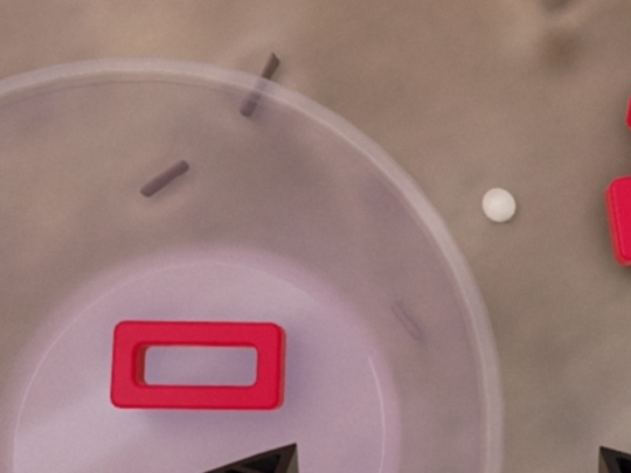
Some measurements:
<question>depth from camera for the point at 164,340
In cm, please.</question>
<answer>29.4 centimetres</answer>
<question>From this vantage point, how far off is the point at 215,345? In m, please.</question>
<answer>0.293 metres</answer>
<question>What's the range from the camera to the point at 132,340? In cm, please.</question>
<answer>29.5 centimetres</answer>
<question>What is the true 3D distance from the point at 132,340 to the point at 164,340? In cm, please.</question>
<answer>0.9 centimetres</answer>
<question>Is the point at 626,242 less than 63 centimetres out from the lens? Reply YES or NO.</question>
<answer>YES</answer>
